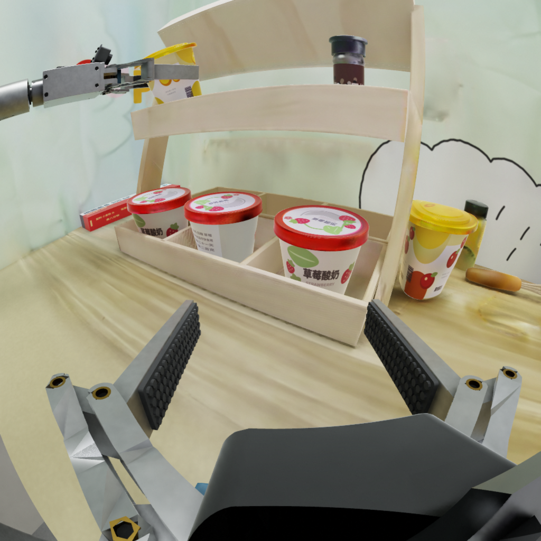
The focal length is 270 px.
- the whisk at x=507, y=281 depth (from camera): 30 centimetres
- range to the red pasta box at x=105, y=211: 53 centimetres
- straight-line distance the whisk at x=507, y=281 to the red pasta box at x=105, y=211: 79 centimetres
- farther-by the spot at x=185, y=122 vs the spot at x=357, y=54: 10 centimetres
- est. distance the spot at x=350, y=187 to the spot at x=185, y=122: 31 centimetres
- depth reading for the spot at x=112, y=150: 55 centimetres
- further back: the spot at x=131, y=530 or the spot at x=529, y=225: the spot at x=529, y=225
